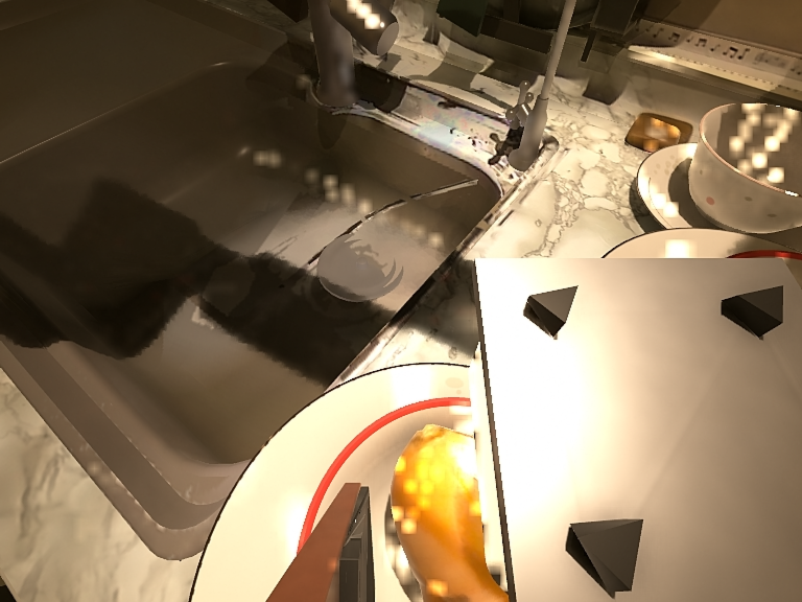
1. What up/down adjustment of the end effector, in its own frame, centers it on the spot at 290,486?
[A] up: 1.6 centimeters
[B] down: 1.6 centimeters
[B]
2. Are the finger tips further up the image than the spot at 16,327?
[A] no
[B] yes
[A]
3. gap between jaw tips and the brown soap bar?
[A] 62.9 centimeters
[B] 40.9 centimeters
[B]
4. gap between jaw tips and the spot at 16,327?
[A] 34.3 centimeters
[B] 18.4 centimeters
[A]
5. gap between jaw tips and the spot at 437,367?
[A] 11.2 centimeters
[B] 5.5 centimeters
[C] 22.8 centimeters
[A]
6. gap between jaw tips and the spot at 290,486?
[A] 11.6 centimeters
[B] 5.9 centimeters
[A]
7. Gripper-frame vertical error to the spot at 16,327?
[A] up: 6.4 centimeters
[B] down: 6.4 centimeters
[A]
